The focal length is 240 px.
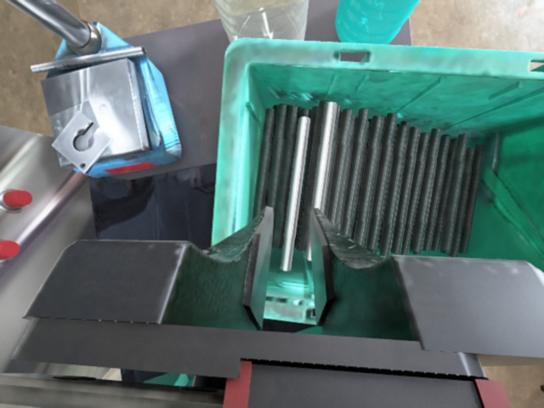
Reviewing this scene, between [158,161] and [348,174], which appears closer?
[348,174]

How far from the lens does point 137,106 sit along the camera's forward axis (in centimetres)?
28.1

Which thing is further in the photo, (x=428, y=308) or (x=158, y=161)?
(x=158, y=161)

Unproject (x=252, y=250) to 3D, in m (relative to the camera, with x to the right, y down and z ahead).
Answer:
(-0.008, 0.018, 0.095)

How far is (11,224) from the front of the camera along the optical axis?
251 millimetres

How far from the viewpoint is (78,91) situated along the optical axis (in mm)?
277

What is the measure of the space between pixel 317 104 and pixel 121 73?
0.228 meters

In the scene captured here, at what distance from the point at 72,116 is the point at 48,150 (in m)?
0.066

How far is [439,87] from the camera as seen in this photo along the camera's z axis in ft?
0.605

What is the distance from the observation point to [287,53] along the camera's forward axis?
0.560 ft

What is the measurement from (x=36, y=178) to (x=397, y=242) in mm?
422

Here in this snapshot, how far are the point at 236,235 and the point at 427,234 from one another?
0.268 meters

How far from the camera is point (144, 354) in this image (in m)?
0.029

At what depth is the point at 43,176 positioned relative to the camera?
29.3 cm

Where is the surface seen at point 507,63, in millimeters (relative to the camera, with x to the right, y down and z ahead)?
(158, -95, 161)

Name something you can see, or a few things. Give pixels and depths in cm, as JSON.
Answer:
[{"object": "silver metal rod", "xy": [328, 139], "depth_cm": 19.8}, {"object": "blue stand", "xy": [139, 138], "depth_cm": 27.9}, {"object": "silver slotted plate", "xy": [64, 142], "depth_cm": 27.7}]

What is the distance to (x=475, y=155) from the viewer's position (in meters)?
0.289

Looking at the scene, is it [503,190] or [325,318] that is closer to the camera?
[325,318]
